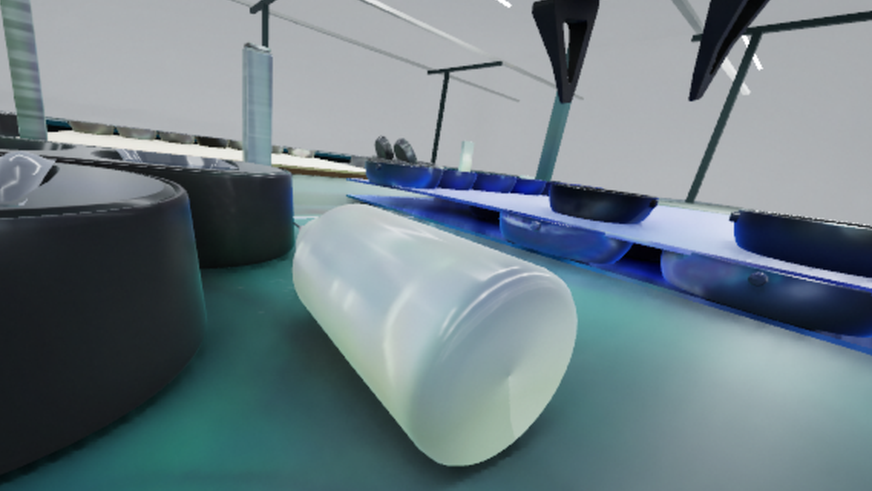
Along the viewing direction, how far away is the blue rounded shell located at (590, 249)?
22.9 centimeters
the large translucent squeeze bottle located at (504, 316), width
3.7 centimeters
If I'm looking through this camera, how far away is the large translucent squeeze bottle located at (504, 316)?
5.5 centimeters
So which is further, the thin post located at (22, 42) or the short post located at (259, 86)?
The short post
